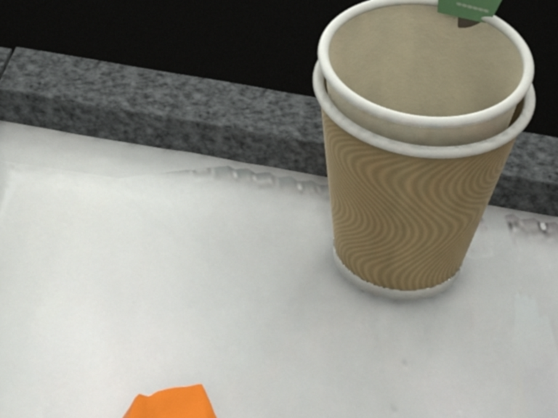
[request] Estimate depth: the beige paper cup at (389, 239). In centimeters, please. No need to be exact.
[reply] 63
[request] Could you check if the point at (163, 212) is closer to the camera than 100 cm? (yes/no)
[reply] Yes.
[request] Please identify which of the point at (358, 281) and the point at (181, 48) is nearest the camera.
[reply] point at (358, 281)
